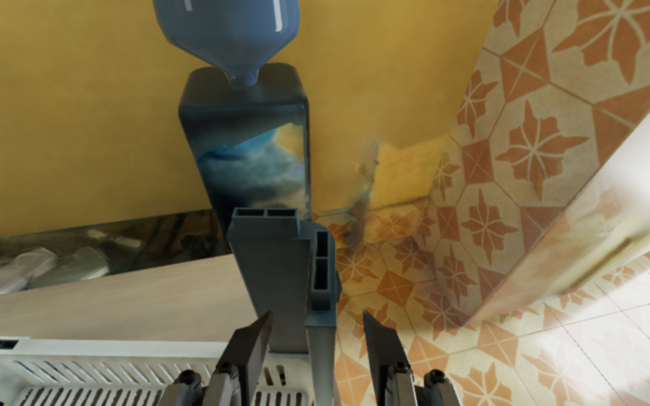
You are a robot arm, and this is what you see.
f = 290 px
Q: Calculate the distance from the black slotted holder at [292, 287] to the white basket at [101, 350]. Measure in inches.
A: 10.3 in.
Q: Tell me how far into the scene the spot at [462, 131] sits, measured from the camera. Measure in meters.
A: 1.007 m.
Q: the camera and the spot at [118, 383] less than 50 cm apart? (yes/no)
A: Yes.
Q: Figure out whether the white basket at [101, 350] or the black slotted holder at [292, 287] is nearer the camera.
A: The black slotted holder.
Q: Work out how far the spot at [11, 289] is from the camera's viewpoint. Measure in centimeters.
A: 78.6 cm.
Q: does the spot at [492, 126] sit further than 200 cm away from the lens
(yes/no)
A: No.
